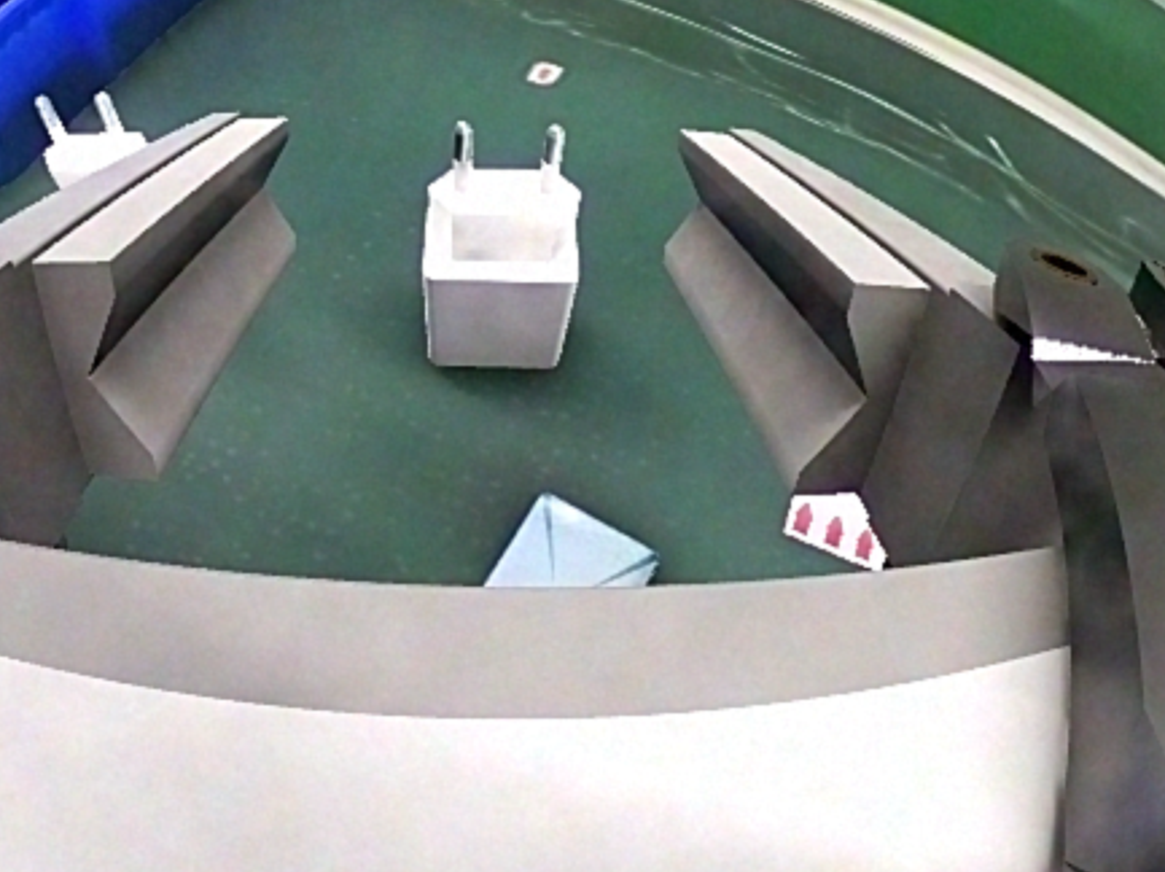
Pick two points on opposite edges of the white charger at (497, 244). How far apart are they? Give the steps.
True size: about 3.7 cm
Edge pixels: (425, 242), (575, 247)
Apparent size = sqrt((575 - 425)^2 + (247 - 242)^2) = 150 px
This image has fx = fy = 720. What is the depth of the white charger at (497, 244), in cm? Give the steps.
Distance from the camera = focal length * true size / apparent size = 720 * 3.7 / 150 = 17.8 cm
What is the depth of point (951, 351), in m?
0.047
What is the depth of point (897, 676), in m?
0.018
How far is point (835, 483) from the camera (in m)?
0.059
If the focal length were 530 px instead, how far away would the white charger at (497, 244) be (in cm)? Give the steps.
Distance from the camera = focal length * true size / apparent size = 530 * 3.7 / 150 = 13.1 cm
